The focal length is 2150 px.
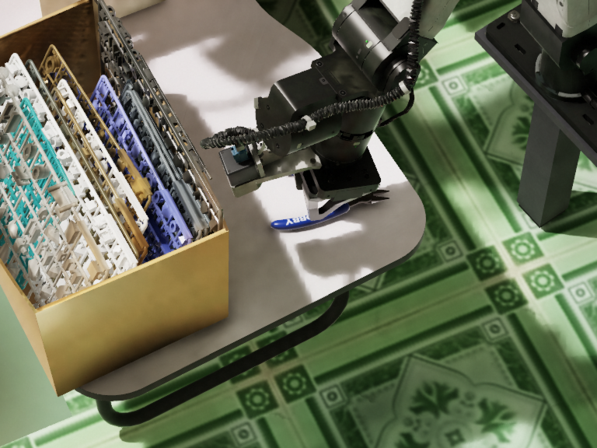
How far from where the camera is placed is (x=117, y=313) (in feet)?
6.627

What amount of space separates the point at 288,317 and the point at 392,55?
1.119 feet

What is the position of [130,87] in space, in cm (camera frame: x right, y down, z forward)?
(-16.4, -13.3, 209.9)

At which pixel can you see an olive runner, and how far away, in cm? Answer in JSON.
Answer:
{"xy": [68, 131], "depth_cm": 207.7}

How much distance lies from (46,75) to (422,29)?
42.6 centimetres

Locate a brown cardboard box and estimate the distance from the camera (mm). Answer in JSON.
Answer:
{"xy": [169, 301], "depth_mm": 2049}

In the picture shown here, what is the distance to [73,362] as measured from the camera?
2.053m

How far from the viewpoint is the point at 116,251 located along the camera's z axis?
2010 millimetres

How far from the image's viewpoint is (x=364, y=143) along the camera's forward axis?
80.48 inches

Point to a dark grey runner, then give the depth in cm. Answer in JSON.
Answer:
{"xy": [120, 67], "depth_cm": 213.0}

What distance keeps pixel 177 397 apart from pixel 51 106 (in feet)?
1.365

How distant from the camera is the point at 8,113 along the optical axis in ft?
6.871

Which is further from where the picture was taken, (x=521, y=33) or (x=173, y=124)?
(x=521, y=33)

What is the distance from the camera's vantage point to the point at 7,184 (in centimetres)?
214.0

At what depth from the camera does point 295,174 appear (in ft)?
7.011

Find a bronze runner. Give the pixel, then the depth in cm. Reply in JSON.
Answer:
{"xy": [121, 208], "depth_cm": 203.1}

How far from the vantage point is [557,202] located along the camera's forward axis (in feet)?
8.053

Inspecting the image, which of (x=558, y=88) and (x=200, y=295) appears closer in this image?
(x=200, y=295)

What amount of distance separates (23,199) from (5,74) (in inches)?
4.86

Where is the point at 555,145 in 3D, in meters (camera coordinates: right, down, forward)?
(0.278, -0.085, 2.325)
